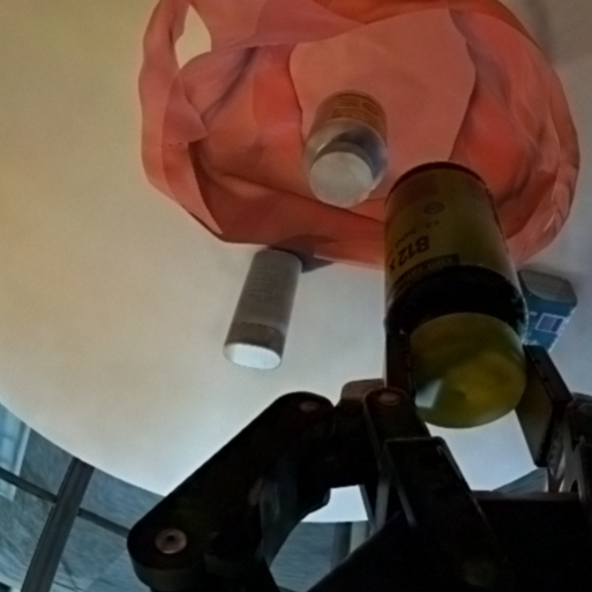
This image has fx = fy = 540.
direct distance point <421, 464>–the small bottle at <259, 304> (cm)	33.7
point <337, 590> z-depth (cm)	7.2
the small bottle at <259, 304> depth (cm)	42.3
